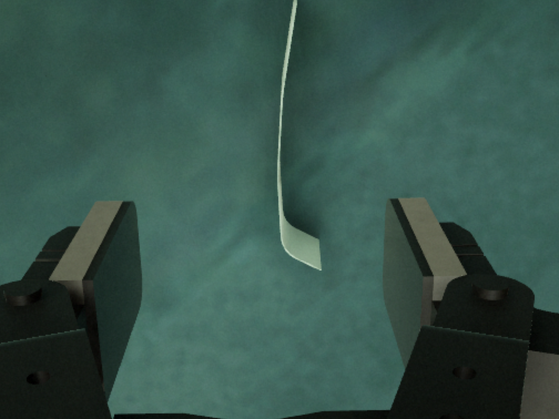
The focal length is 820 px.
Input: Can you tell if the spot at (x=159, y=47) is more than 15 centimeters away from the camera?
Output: Yes.
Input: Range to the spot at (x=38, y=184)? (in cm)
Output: 21.6 centimeters.
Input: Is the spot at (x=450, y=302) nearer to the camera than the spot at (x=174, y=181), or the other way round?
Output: The spot at (x=450, y=302).
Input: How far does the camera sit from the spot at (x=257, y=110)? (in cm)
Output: 20.9 centimeters.
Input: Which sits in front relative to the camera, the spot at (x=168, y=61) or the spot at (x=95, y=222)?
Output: The spot at (x=95, y=222).
